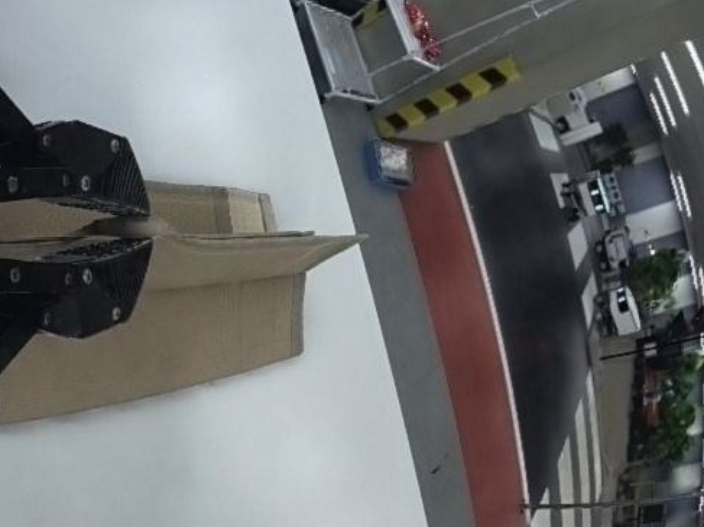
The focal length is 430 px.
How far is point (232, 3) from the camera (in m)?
0.47
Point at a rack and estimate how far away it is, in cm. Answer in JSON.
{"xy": [337, 61], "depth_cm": 201.1}
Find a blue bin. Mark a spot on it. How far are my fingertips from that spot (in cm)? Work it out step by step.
Where the fingertips would meet: pixel (140, 227), depth ≈ 19.8 cm
Blue bin: pixel (393, 160), depth ≈ 206.1 cm
Forward = object depth - fingertip depth = 206.1 - 19.8 = 186.3 cm
Right of the fingertips ≈ 49.7 cm
Down from the fingertips ≈ -23.0 cm
Total distance = √(forward² + right² + down²) = √(186.3² + 49.7² + (-23.0)²) = 194.2 cm
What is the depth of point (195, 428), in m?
0.30
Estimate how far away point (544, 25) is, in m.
1.60
